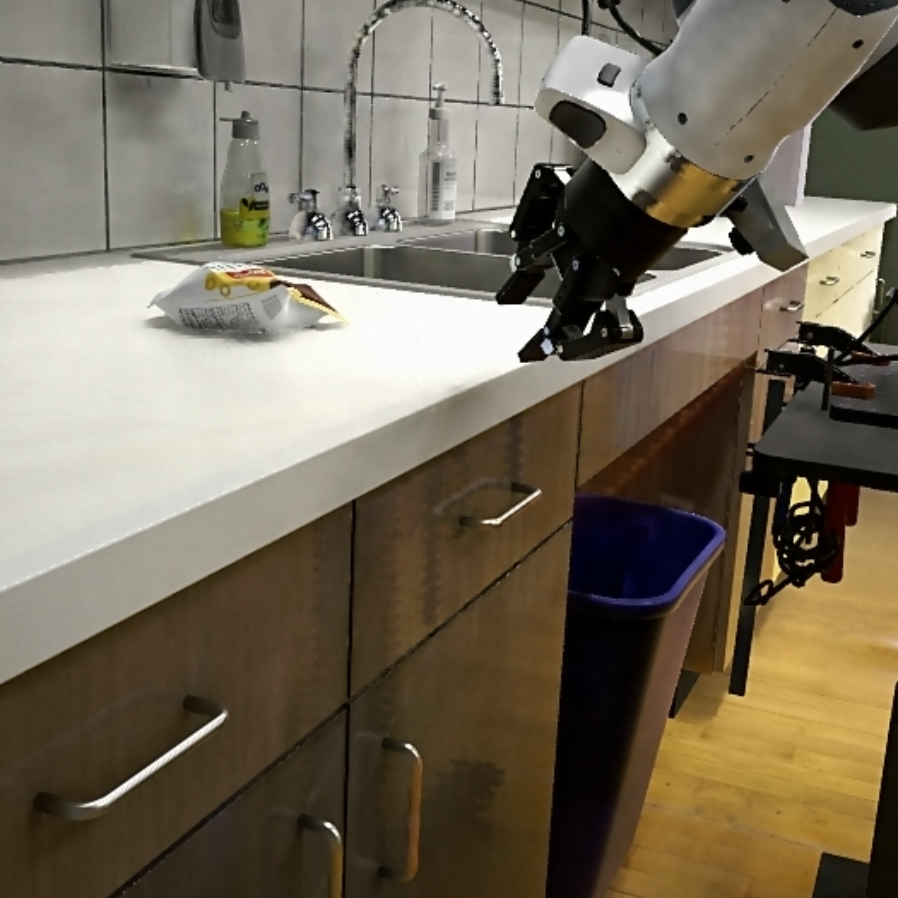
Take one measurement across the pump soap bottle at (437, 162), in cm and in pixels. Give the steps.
Physical size ≈ 16.6 cm
Endpoints: (437, 119), (437, 225)
Apparent size = 225 − 119 = 106 px
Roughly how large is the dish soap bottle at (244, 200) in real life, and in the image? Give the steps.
Physical size ≈ 13.0 cm
Endpoints: (244, 138), (244, 248)
Apparent size = 248 − 138 = 110 px
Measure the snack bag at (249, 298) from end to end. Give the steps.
Physical size ≈ 13.7 cm
Endpoints: (160, 292), (329, 304)
Apparent size = √((329 − 160)² + (304 − 292)²) = 169 px
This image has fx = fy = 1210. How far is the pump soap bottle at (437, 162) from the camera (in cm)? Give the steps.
Distance from the camera = focal length × physical size / apparent size = 1210 × 16.6 / 106 = 189.5 cm
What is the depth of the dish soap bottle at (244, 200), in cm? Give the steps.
Distance from the camera = focal length × physical size / apparent size = 1210 × 13.0 / 110 = 143.0 cm
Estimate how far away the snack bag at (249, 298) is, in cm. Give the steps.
Distance from the camera = focal length × physical size / apparent size = 1210 × 13.7 / 169 = 98.1 cm
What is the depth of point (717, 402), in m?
2.042
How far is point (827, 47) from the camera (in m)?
0.586
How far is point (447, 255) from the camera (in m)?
1.660
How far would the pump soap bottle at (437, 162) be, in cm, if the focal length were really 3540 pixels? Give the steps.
Distance from the camera = focal length × physical size / apparent size = 3540 × 16.6 / 106 = 554.4 cm
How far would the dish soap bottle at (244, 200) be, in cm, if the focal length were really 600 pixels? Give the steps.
Distance from the camera = focal length × physical size / apparent size = 600 × 13.0 / 110 = 70.9 cm
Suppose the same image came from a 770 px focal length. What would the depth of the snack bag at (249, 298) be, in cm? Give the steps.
Distance from the camera = focal length × physical size / apparent size = 770 × 13.7 / 169 = 62.4 cm
